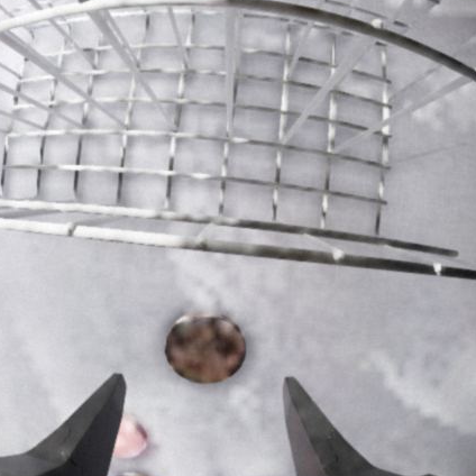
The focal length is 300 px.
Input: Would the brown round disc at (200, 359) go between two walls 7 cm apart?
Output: yes
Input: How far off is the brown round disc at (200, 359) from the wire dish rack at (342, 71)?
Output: around 15.4 cm
